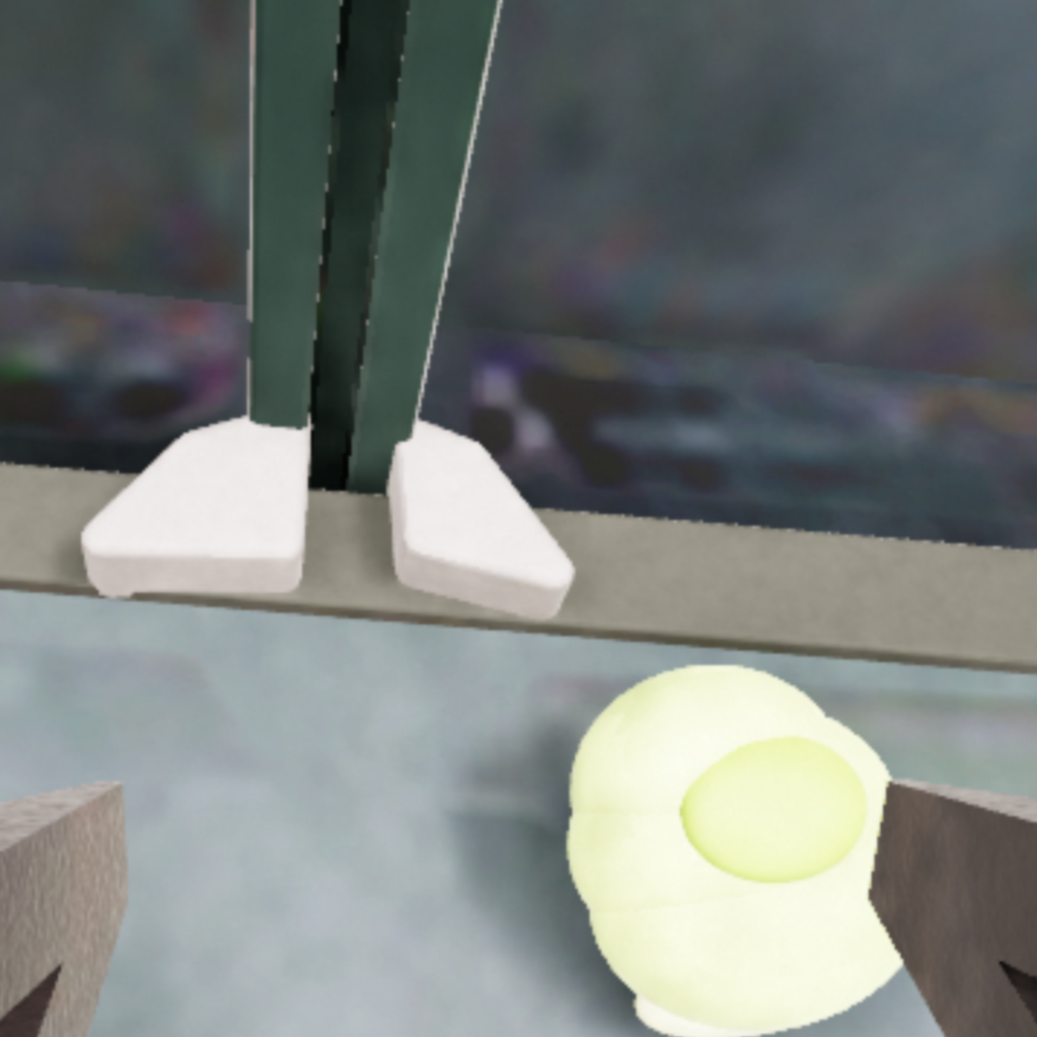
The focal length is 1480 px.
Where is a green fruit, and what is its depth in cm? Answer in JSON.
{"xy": [768, 925], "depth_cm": 17.9}
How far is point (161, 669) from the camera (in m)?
0.22
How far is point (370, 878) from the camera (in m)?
0.21
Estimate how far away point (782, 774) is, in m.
0.18
